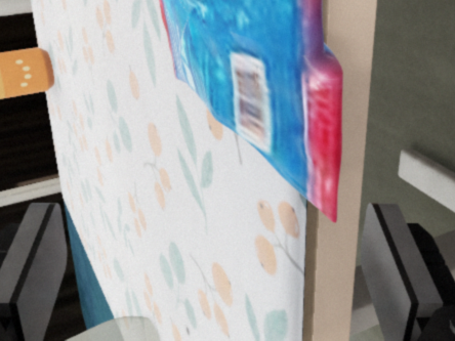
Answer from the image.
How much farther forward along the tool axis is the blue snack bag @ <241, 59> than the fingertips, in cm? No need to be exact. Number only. 8
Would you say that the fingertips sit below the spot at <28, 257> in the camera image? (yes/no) No.
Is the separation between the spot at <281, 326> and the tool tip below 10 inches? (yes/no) Yes.
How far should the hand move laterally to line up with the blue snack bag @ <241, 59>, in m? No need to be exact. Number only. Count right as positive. 0.01
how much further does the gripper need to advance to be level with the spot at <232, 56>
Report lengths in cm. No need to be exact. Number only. 9
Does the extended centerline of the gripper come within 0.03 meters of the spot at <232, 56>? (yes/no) Yes.
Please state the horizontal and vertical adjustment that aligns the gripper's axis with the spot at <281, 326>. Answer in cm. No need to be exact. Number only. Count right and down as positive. 4, 14
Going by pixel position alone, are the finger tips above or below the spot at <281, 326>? Above.
